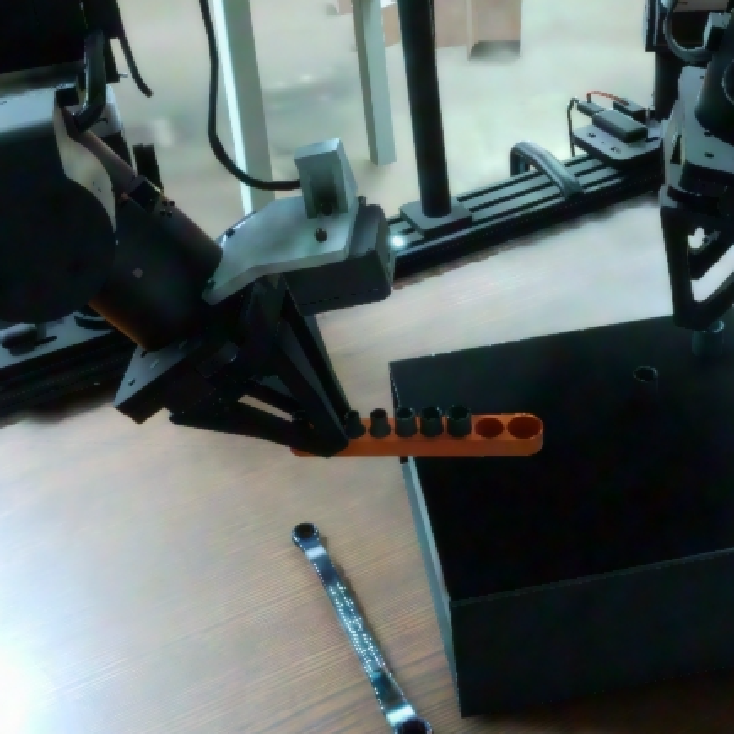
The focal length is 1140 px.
Operator: Is the wrench at (400,714) more than 330 mm from where the picture was taken?
Robot: Yes.
Operator: Estimate the distance between the camera and the spot at (189,267). Measure in mm. Use a full sentence.
Robot: In this image, the depth of the spot at (189,267) is roughly 485 mm.
Operator: How far does the camera sit from the orange socket strip at (513,439) (mm)? Use a full sentence.
Robot: Seen from the camera, the orange socket strip at (513,439) lies at a depth of 537 mm.
Operator: At what distance from the camera does the spot at (616,663) appear (mm)? Tell me briefly.
Robot: The scene depth at the spot at (616,663) is 538 mm.
Operator: Depth estimate for the spot at (78,353), please. Measure in mm. Answer in a sentence.
Robot: The distance from the camera to the spot at (78,353) comes out to 772 mm.
